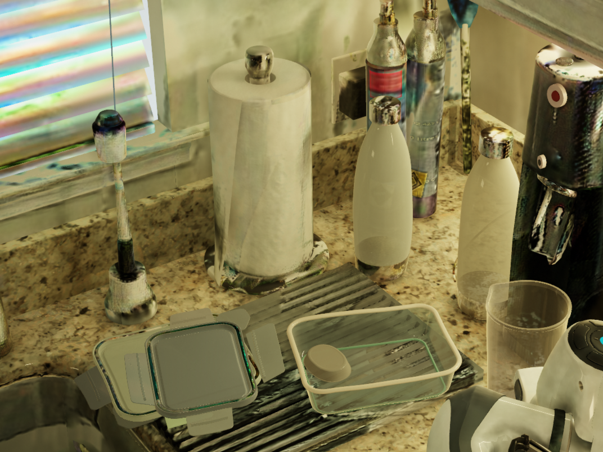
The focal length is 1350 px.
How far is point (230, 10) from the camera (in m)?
1.897
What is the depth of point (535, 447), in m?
1.126
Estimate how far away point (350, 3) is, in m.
2.014
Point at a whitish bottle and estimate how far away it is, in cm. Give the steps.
Position in the image: (377, 180)
Opposite edges: (353, 188), (412, 188)
Apparent size = 412 − 353 = 59 px
Actual size ≈ 8.2 cm
Depth = focal length × actual size / apparent size = 1350 × 8.2 / 59 = 187.6 cm
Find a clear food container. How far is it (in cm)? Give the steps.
Position in the image: (364, 335)
Opposite edges: (298, 368), (453, 343)
Apparent size = √((453 − 298)² + (368 − 343)²) = 157 px
Actual size ≈ 20.4 cm
Depth = focal length × actual size / apparent size = 1350 × 20.4 / 157 = 175.4 cm
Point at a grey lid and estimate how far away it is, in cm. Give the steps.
Position in the image: (203, 370)
Opposite edges: (127, 379), (251, 366)
Apparent size = √((251 − 127)² + (379 − 366)²) = 125 px
Actual size ≈ 15.9 cm
Depth = focal length × actual size / apparent size = 1350 × 15.9 / 125 = 171.7 cm
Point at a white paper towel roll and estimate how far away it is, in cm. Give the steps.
Position in the image: (274, 182)
Opposite edges: (212, 172), (312, 169)
Apparent size = √((312 − 212)² + (172 − 169)²) = 100 px
Actual size ≈ 14.2 cm
Depth = focal length × actual size / apparent size = 1350 × 14.2 / 100 = 191.7 cm
